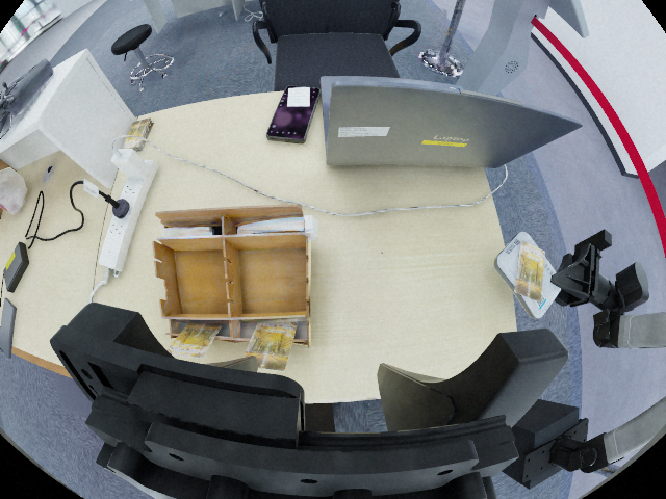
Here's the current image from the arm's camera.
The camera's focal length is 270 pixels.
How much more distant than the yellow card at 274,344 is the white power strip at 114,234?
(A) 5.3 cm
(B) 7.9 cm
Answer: B
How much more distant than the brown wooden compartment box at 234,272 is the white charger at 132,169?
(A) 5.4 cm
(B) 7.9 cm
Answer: A
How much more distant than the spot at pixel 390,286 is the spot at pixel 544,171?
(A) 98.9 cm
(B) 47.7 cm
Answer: A
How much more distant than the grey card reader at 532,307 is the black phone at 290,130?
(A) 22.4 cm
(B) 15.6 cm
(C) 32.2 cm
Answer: B
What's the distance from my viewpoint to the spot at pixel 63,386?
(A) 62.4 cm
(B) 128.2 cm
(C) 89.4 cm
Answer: C
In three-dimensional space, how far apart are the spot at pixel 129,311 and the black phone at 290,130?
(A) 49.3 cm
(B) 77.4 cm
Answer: A
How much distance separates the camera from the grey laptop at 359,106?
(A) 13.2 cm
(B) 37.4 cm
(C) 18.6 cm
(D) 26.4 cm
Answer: D
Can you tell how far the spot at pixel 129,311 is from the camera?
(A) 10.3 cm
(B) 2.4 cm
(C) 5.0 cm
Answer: C
